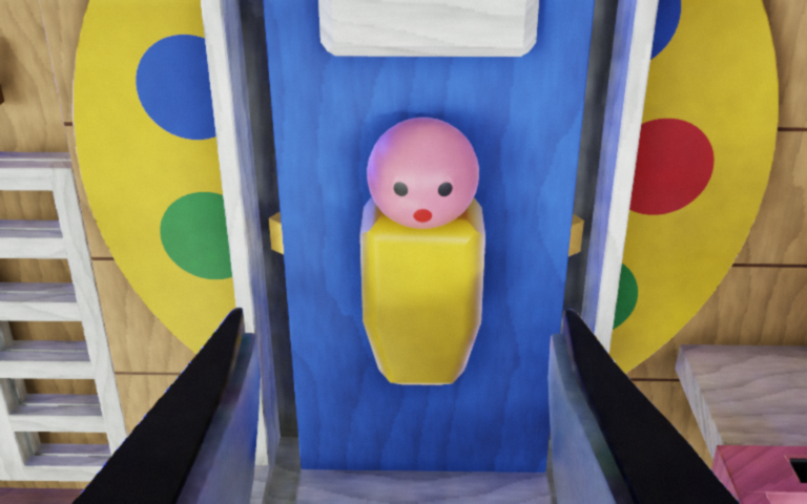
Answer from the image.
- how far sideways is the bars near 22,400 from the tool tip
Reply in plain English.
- For the bars near 22,400: 11.2 cm to the left.
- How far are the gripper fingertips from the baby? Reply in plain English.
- Close to 1.6 cm.
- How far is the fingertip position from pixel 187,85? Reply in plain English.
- approx 7.2 cm
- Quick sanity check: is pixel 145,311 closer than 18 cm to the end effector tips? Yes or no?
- Yes
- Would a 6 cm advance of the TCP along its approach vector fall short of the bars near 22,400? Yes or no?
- Yes
